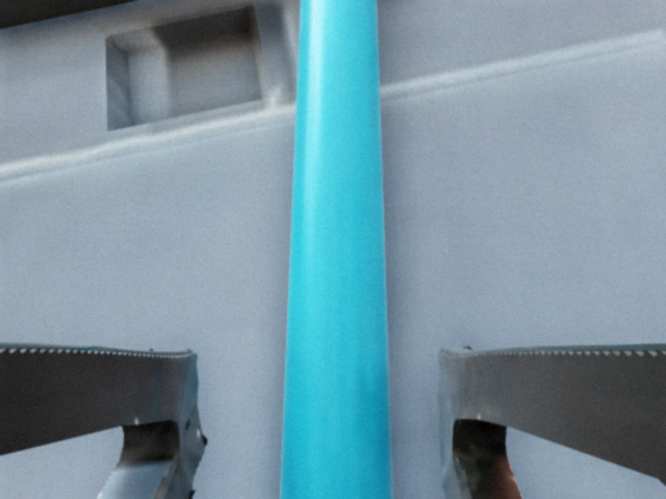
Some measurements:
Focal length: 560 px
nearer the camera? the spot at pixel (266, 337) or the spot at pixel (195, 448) spot at pixel (195, 448)
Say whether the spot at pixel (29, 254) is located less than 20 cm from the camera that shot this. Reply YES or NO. YES
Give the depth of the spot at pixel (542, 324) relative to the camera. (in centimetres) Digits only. 11.6
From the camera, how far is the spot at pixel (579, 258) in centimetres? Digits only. 12.1
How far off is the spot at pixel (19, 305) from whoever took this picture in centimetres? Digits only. 12.6
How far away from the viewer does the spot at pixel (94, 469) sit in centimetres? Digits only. 11.0
